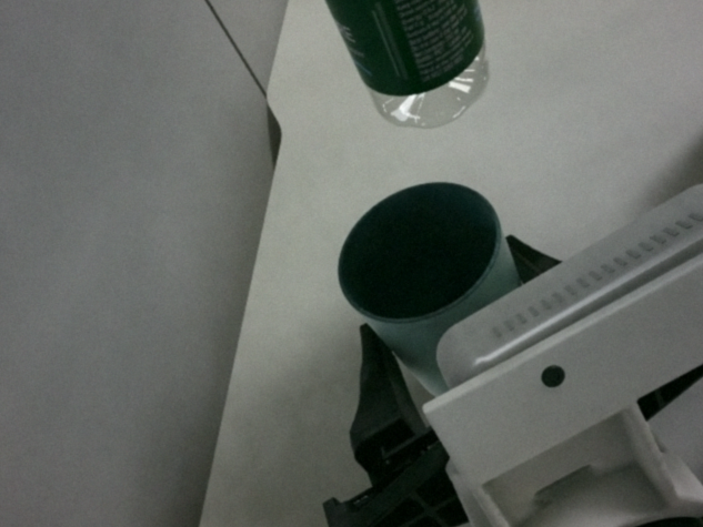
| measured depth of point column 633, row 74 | 17 inches |
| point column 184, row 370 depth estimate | 16 inches |
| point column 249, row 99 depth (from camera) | 20 inches |
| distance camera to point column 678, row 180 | 15 inches |
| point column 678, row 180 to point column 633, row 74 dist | 4 inches |
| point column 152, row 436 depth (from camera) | 15 inches |
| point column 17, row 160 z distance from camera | 11 inches |
